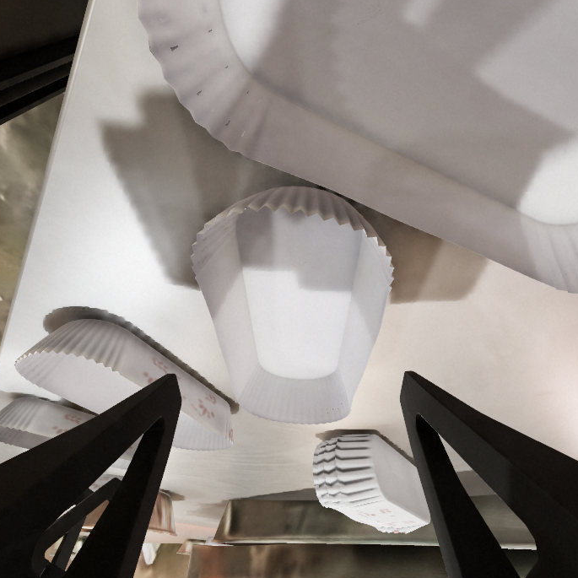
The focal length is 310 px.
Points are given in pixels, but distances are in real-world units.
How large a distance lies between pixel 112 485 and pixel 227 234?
0.256 meters

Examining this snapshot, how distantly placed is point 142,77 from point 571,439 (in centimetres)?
35.6

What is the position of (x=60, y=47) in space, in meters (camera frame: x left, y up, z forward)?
(0.264, 0.279, 0.377)

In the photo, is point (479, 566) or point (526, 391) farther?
point (526, 391)

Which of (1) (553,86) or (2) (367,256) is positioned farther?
(2) (367,256)

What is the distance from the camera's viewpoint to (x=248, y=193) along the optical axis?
109 mm

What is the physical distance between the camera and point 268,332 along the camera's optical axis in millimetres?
167

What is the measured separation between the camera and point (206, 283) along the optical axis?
0.353 ft

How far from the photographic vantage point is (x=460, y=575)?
0.074m

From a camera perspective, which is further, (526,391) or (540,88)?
(526,391)

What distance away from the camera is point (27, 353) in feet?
0.503

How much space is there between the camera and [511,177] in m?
0.095

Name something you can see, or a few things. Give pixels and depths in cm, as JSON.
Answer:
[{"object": "white paper cup", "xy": [278, 309], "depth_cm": 15.2}]

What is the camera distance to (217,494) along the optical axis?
549mm

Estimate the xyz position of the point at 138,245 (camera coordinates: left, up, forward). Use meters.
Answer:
(0.062, 0.018, 0.131)

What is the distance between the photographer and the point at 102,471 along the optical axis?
0.230 ft

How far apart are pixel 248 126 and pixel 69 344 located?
0.139m

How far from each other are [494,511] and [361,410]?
203 mm
